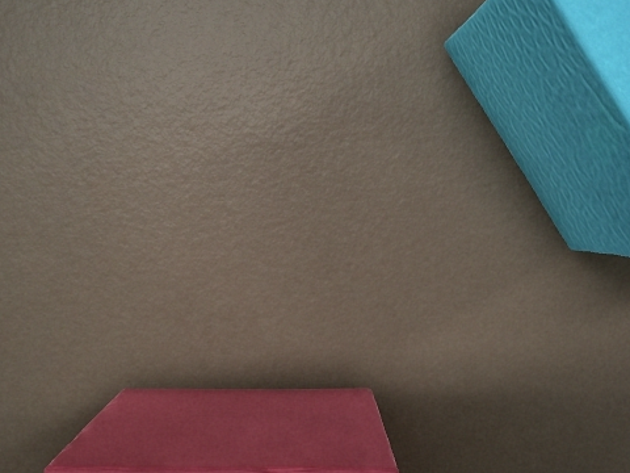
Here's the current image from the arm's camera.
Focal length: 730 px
Tell me how far it is between the surface at (374, 267) and the surface at (366, 292). In centimetres, please. Return JSON.
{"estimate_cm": 0.6}
hey which is further back, the surface at (596, 99) or the surface at (463, 199)
Return JSON.
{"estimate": "surface at (463, 199)"}
How far does the surface at (565, 315) lie from the point of view of this shot? In centimetres, please. Return JSON.
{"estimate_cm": 18.2}
Give the depth of the surface at (366, 292) relative to the camera. In centimetres, please. Return JSON.
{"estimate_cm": 18.0}
